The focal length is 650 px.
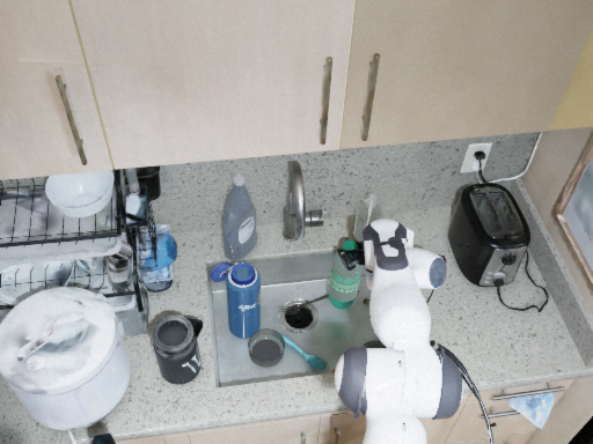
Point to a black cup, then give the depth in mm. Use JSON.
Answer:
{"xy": [181, 362], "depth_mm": 1549}

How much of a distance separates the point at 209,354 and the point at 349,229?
57.9cm

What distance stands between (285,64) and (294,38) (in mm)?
54

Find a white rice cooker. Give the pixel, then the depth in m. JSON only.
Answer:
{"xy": [50, 368], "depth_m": 1.381}

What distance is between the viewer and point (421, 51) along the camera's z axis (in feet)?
3.887

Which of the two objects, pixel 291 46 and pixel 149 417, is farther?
pixel 149 417

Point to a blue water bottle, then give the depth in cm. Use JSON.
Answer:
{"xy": [248, 320], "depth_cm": 181.7}

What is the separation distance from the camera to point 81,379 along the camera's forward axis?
1.387 meters

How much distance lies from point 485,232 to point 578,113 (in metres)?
0.449

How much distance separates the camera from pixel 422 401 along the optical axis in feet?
3.528

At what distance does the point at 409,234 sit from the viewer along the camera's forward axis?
1.604 meters

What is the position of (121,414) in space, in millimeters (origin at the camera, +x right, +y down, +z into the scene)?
(-426, 468, 1578)

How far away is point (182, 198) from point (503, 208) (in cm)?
90.9

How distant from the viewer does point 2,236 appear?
1586 mm

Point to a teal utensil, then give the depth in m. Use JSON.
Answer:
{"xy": [317, 363], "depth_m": 1.848}

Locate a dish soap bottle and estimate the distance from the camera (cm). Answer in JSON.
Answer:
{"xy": [236, 241], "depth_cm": 181.9}

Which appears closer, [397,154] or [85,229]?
[85,229]

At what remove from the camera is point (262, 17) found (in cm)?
108.1

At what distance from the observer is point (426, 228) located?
1986mm

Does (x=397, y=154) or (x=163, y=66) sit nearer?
(x=163, y=66)

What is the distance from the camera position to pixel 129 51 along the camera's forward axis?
1091mm

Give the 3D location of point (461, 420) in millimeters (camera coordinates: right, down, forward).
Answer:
(479, 577, 1887)
